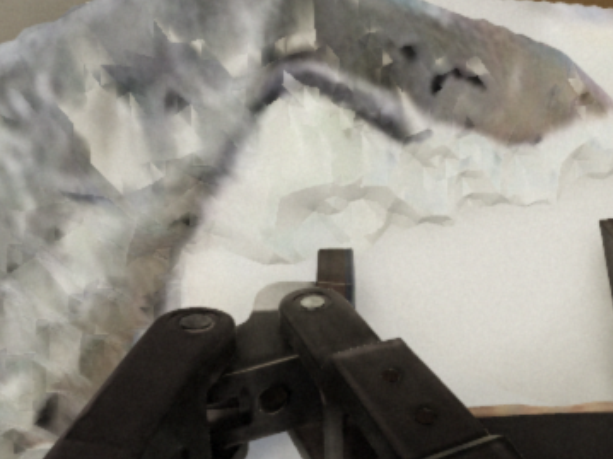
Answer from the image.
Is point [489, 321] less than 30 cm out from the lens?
yes
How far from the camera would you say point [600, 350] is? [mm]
144
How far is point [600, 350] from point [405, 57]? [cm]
7.0
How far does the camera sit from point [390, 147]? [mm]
141
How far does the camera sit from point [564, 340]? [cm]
14.4
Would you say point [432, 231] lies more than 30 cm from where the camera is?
no
